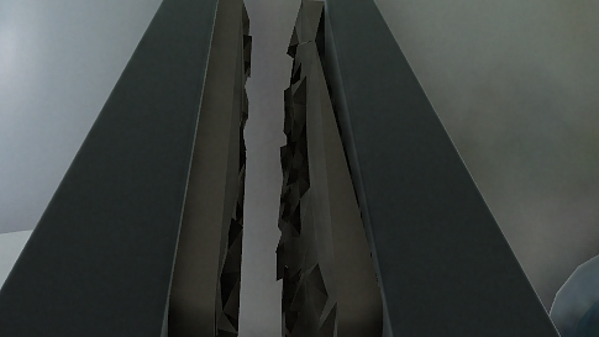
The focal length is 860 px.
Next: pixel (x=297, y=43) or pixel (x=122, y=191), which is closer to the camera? pixel (x=122, y=191)
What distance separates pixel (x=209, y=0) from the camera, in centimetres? 7.1
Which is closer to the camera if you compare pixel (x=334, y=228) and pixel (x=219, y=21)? pixel (x=334, y=228)
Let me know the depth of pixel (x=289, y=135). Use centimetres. 7.0
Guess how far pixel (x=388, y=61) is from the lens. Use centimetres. 6.1
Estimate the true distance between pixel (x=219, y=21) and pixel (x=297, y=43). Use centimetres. 0.8
